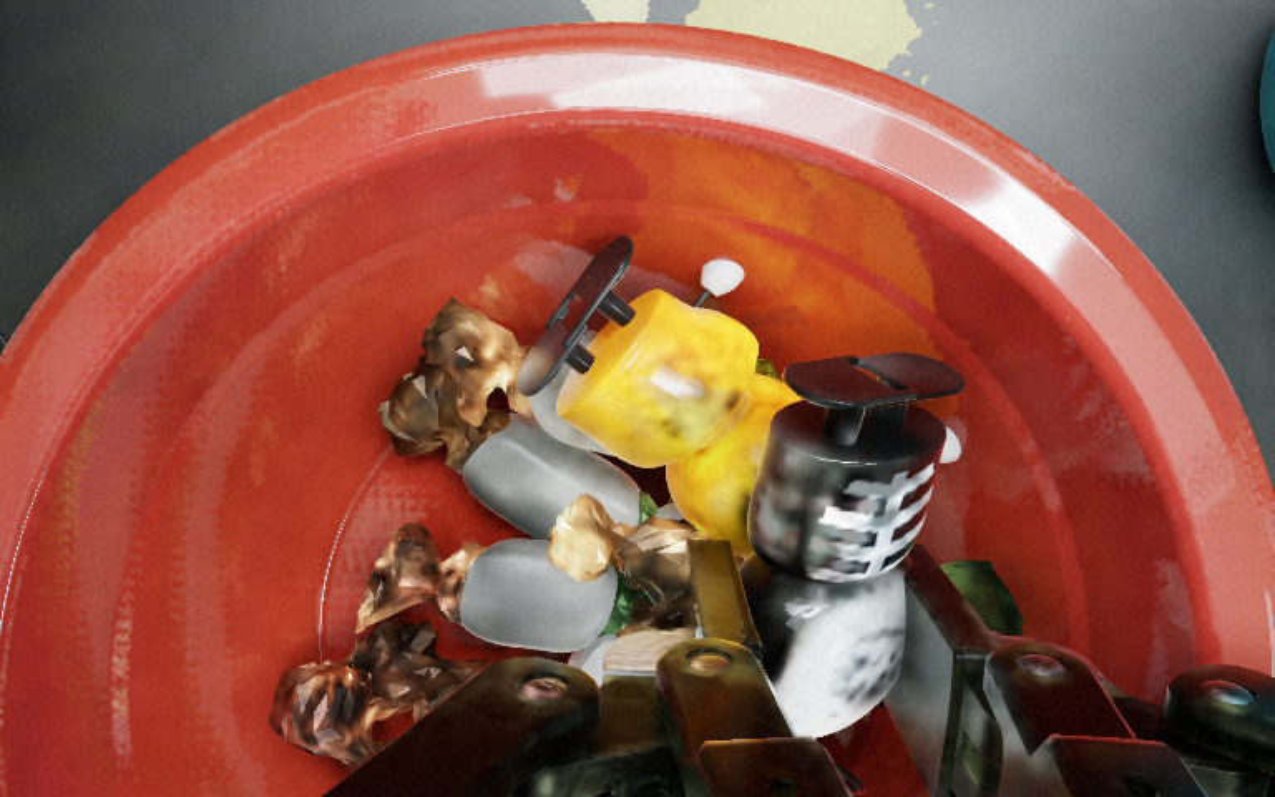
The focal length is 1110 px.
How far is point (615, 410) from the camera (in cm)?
15.6
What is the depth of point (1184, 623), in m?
0.136
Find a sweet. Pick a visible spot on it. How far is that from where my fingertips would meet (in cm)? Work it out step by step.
Where the fingertips would meet: pixel (799, 598), depth ~ 17.0 cm
Sweet: pixel (523, 578), depth ~ 17.4 cm
Forward = object depth - fingertip depth = 17.4 - 17.0 = 0.4 cm
Right of the fingertips ~ -4.3 cm
Down from the fingertips ~ -0.3 cm
Straight-line distance = sqrt(forward**2 + right**2 + down**2) = sqrt(0.4**2 + (-4.3)**2 + (-0.3)**2) = 4.3 cm
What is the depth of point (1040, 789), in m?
0.103
